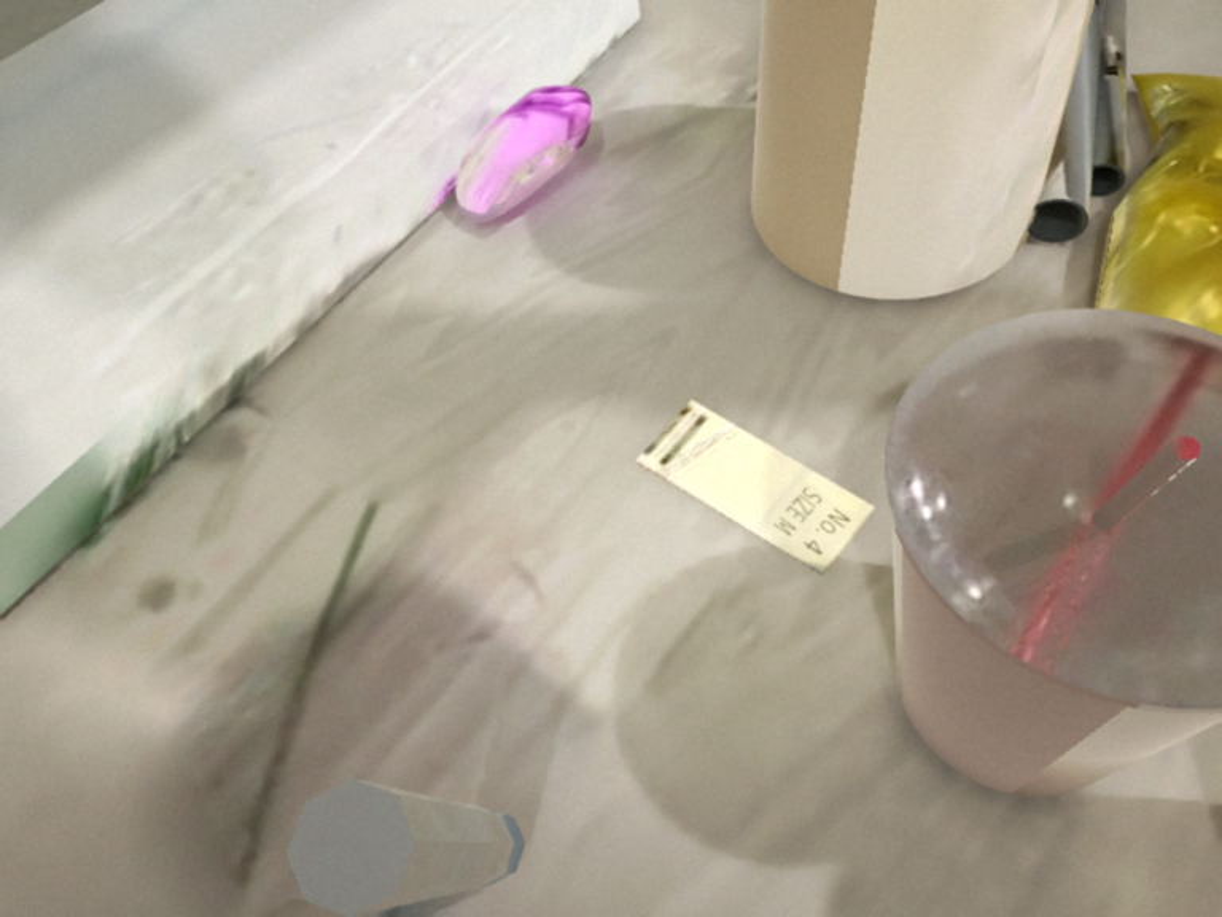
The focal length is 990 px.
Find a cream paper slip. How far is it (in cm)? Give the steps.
Pixel: (772, 505)
Edges: (665, 429), (848, 541)
Size in the image = sqrt((848 - 665)^2 + (541 - 429)^2) = 215 px
Physical size ≈ 9.2 cm
Depth = focal length * physical size / size in the image = 990 * 9.2 / 215 = 42.4 cm
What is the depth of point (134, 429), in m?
0.433
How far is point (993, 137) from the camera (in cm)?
39.0
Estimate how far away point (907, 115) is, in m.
0.380
